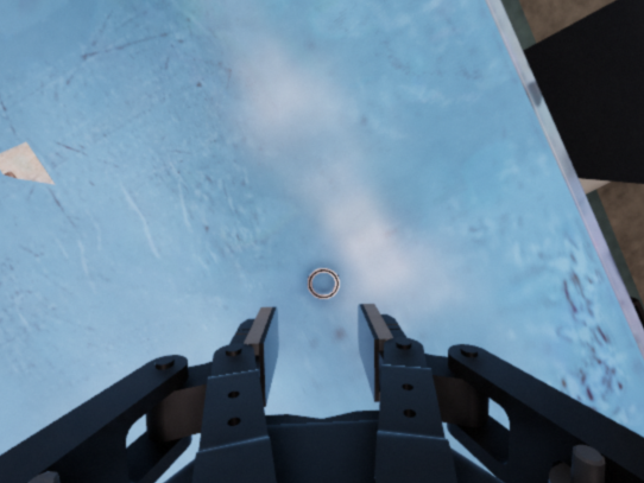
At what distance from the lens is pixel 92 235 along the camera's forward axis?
225 mm

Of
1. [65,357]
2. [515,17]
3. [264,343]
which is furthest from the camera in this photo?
[515,17]

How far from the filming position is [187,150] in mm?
211

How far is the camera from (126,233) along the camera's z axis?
224mm

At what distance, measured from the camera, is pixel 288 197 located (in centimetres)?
21.7

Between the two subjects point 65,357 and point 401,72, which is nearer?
point 401,72

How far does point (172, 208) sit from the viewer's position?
0.721 feet

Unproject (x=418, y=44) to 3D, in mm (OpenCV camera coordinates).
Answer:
(57, -117, 193)

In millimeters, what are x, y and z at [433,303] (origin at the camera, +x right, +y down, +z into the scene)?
(74, 39, 232)

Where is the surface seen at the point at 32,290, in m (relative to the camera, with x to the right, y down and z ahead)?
(-0.189, 0.030, 0.235)

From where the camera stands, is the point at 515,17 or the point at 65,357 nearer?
the point at 65,357

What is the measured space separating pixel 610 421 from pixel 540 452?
16 millimetres

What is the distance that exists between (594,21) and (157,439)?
1.142ft

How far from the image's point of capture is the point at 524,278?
22.7 cm

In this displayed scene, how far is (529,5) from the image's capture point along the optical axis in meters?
0.859

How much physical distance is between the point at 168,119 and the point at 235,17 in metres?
0.072

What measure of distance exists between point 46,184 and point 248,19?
0.161m

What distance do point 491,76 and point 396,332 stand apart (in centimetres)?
16.5

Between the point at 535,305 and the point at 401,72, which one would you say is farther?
the point at 535,305

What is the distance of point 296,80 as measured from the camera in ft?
0.654

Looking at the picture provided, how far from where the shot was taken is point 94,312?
0.781 ft

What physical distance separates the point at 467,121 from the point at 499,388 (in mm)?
165

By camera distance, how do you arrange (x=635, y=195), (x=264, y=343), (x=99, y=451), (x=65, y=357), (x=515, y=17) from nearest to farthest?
(x=99, y=451), (x=264, y=343), (x=65, y=357), (x=515, y=17), (x=635, y=195)
